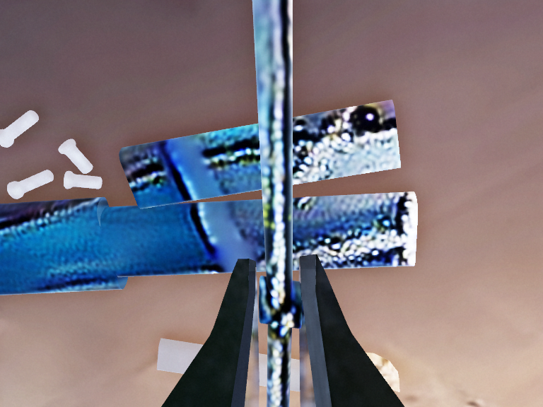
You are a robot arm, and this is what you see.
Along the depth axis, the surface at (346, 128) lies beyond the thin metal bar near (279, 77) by 1.2 inches.
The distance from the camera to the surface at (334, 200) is 6.0 inches.
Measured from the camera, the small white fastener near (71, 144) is 5.9 inches away.
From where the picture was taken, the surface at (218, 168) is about 5.8 inches away.
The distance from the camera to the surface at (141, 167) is 5.9 inches.
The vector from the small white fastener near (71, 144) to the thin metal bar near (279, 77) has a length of 2.7 inches.
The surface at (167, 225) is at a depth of 6.1 inches.
